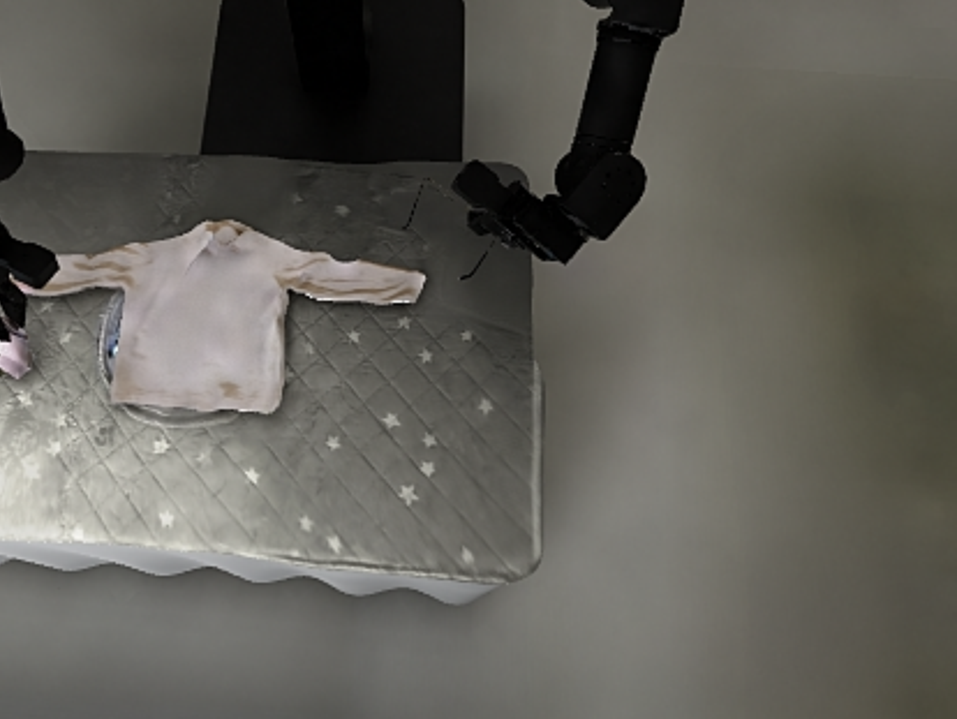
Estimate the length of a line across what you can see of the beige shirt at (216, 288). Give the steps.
Real size ≈ 32.4 cm
Edges: (212, 411), (219, 221)
Apparent size = sqrt((219 - 212)^2 + (411 - 221)^2) = 190 px
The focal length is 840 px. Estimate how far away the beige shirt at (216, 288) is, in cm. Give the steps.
Depth = focal length * real size / apparent size = 840 * 32.4 / 190 = 143.2 cm
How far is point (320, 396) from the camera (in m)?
1.324
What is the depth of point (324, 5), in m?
1.617
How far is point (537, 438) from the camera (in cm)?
129.3
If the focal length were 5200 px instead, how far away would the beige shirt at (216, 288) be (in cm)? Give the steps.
Depth = focal length * real size / apparent size = 5200 * 32.4 / 190 = 886.7 cm
